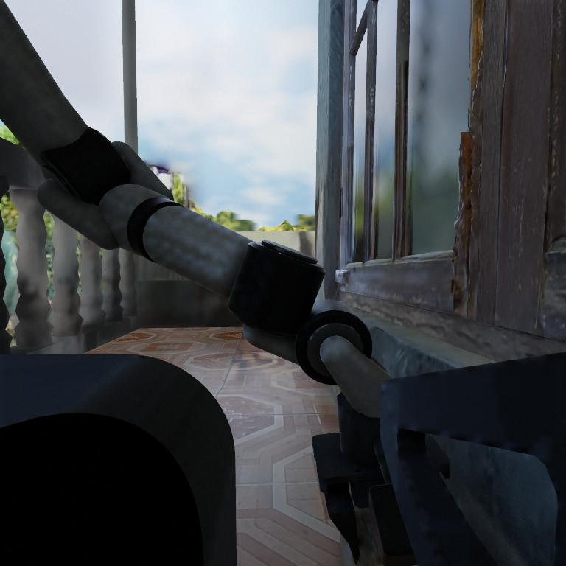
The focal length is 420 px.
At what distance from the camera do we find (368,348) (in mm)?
311

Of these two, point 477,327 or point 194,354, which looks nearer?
point 477,327

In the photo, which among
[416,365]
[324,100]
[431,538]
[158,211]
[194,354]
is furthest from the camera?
[194,354]

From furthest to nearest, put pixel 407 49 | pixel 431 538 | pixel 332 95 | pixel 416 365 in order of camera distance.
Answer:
1. pixel 332 95
2. pixel 407 49
3. pixel 416 365
4. pixel 431 538

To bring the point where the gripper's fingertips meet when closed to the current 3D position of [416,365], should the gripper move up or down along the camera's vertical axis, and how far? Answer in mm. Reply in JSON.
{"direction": "down", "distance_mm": 66}

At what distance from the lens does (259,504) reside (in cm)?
57.1

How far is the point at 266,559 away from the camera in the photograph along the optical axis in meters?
0.462

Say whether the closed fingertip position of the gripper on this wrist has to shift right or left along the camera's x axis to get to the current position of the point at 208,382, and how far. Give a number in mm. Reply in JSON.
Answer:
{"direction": "left", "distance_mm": 198}

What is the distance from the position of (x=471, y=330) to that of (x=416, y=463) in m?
0.379

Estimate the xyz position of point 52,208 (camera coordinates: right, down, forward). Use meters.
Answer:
(-0.239, -0.078, 0.435)

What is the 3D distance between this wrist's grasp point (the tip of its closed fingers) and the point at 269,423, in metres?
0.817

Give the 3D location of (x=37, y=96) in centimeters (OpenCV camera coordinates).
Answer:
(-24.6, -18.7, 42.1)

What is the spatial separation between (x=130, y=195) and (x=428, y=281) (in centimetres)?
36.6

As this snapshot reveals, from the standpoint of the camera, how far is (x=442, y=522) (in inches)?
2.83

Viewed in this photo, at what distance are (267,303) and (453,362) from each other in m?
0.208

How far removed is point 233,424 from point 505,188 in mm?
695

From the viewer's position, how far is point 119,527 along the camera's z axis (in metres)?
0.024

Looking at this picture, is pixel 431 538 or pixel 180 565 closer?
pixel 180 565

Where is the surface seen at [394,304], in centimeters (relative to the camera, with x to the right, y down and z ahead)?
(18.2, 3.5, 68.1)

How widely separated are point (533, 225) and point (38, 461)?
36.9 centimetres

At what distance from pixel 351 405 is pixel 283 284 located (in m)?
0.114

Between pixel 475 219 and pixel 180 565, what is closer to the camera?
pixel 180 565

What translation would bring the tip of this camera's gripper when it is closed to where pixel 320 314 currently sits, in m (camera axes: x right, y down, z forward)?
(0.041, -0.007, 0.208)

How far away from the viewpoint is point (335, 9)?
3.917 ft

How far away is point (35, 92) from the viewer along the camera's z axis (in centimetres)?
42.0

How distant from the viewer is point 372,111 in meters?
0.883

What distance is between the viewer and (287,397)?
105.3 cm
